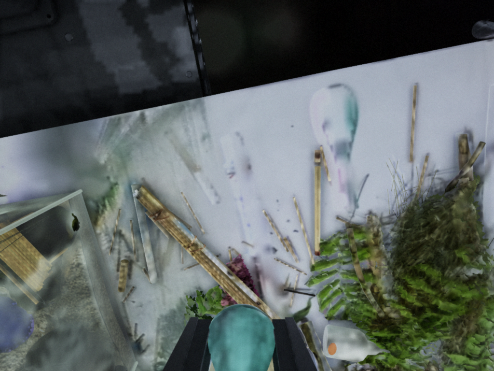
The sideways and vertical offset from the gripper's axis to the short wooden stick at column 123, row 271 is 0.141 m left and 0.028 m down.
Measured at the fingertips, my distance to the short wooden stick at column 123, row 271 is 0.233 m.
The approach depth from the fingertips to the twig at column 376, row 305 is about 0.178 m.
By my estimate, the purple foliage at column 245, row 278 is 0.366 m from the camera.
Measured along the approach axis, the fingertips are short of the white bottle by 0.169 m.
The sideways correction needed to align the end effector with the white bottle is 0.124 m right.
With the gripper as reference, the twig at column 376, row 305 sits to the right.
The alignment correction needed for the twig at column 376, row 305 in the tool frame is 0.153 m right and 0.067 m down.
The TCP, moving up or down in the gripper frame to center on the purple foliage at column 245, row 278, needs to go 0.036 m down.
